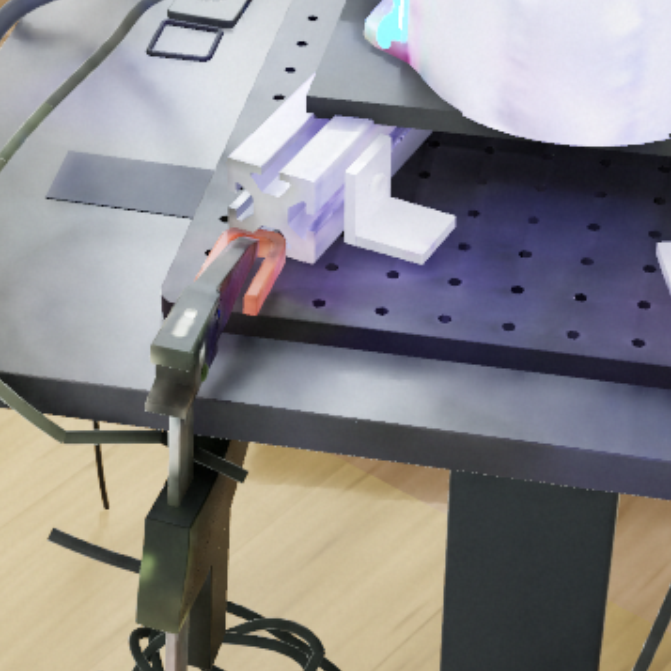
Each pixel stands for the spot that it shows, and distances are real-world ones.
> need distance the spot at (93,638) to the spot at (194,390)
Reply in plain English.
approx 1003 millimetres
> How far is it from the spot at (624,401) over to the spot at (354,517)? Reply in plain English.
Around 1066 millimetres, point to point.
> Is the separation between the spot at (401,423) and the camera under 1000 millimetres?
yes
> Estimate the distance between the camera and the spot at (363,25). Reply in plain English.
Somewhere near 921 millimetres.
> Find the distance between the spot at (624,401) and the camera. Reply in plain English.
Depth: 816 millimetres.
